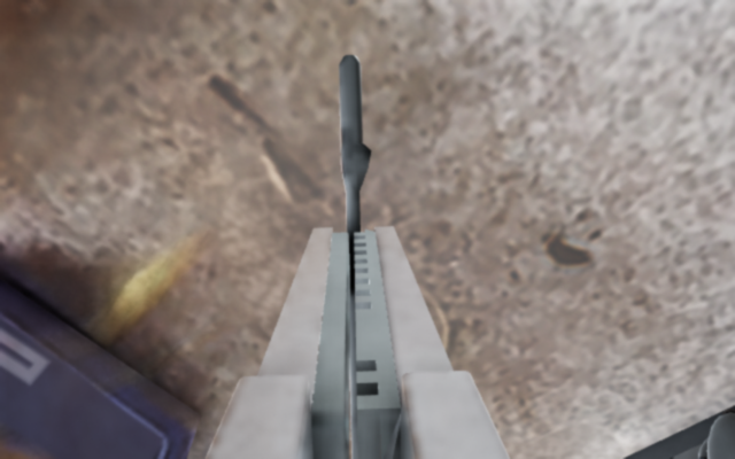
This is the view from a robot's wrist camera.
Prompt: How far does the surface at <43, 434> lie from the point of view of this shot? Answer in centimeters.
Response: 27.1 centimeters

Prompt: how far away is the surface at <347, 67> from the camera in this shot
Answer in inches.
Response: 3.8 inches

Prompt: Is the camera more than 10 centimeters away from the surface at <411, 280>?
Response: Nope

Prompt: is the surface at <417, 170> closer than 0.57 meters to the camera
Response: Yep

